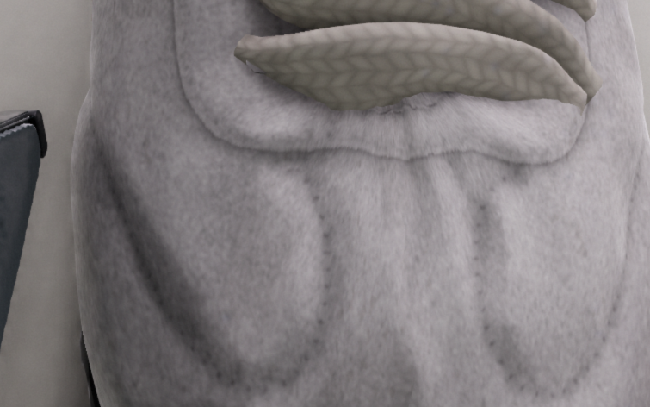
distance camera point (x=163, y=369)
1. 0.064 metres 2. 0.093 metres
2. 0.093 metres

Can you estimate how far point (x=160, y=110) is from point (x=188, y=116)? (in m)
0.004 metres.

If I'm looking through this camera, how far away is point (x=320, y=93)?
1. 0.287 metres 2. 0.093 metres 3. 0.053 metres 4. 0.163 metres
2. 0.093 metres

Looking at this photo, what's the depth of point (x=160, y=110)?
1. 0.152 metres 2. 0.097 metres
2. 0.097 metres

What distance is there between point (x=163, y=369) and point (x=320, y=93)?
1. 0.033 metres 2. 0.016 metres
1. 0.033 metres

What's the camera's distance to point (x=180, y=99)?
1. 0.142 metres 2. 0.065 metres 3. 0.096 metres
3. 0.096 metres

